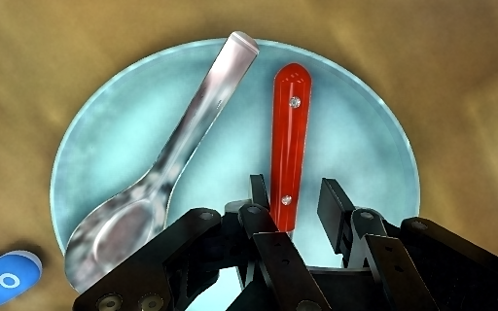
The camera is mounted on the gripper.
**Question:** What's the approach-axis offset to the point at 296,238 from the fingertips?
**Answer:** 0.8 centimeters

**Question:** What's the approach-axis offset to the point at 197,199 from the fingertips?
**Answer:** 0.6 centimeters

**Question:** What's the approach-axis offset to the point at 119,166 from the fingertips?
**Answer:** 0.5 centimeters

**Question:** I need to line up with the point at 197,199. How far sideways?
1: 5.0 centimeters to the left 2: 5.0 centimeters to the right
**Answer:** 1

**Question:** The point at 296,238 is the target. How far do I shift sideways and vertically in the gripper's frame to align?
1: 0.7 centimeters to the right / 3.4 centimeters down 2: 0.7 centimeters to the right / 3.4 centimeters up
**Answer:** 1

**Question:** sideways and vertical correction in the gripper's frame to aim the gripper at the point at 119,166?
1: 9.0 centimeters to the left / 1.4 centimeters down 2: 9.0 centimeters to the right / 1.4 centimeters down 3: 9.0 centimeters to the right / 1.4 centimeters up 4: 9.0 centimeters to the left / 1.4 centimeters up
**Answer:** 4

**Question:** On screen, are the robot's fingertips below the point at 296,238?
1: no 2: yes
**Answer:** 1

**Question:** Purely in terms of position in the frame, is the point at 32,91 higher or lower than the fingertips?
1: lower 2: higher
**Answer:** 2

